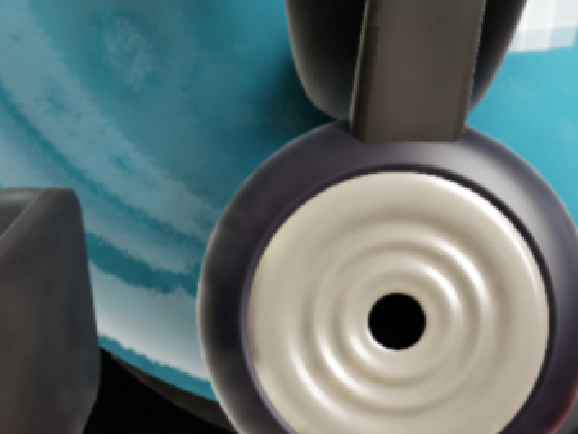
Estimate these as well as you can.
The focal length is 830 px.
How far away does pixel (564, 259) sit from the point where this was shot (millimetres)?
It's about 74 millimetres away.
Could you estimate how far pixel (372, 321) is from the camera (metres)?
Maybe 0.077 metres.
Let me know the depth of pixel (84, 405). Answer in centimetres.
Its depth is about 7.7 centimetres.
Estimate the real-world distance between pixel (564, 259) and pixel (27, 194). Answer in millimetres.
I get 47 millimetres.
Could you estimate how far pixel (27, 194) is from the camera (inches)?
I'd estimate 2.8 inches.
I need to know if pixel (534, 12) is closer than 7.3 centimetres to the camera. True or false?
False
